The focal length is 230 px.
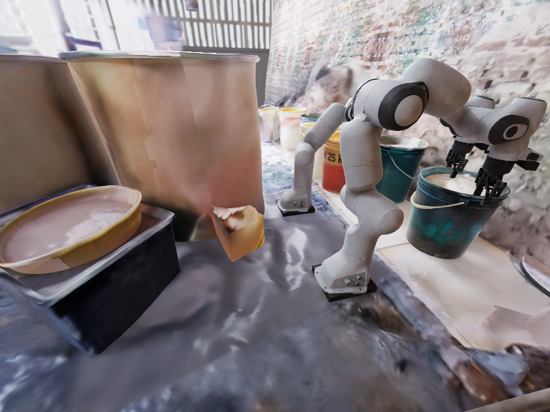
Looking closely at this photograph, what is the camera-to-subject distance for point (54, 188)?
101.2 centimetres

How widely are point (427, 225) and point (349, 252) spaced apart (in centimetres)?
45.8

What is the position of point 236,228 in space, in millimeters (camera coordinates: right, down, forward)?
(-196, 116, 1181)

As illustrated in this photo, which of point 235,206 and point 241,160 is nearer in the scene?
point 241,160

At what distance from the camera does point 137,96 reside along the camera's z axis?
820 millimetres

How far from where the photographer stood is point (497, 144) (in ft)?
2.254

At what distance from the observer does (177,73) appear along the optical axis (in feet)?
2.670

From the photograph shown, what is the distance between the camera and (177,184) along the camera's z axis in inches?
39.77

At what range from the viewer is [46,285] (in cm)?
63.1

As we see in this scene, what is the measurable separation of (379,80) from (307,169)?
68.6cm

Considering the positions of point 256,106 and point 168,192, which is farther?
point 256,106

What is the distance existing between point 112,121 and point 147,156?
0.176 metres

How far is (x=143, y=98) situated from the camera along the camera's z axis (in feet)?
2.706

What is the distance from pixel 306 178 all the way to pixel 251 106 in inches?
18.96

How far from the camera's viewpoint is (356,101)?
0.637 metres

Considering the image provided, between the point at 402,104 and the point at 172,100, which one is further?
the point at 172,100

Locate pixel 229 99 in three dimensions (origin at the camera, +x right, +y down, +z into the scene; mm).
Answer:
(-188, -439, 950)
